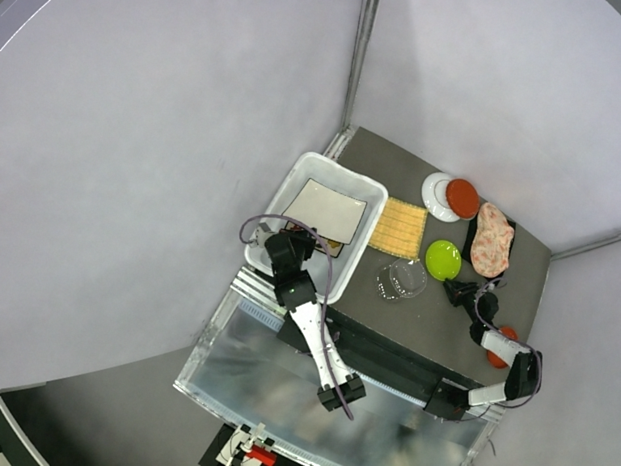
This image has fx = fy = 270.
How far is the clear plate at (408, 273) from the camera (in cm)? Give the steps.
Real span ≈ 14.3 cm
Edge pixels: (399, 258), (417, 294)
Span in pixels = √((417 − 399)² + (294 − 258)²) = 40 px
Depth = focal length × real span / span in pixels = 270 × 14.3 / 40 = 96.5 cm
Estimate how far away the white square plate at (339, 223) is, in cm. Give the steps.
Real span ≈ 21.7 cm
Edge pixels: (294, 198), (358, 225)
Span in pixels = √((358 − 294)² + (225 − 198)²) = 69 px
Depth = focal length × real span / span in pixels = 270 × 21.7 / 69 = 84.9 cm
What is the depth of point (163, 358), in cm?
153.7
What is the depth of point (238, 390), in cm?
83.0
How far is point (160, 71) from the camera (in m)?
0.248
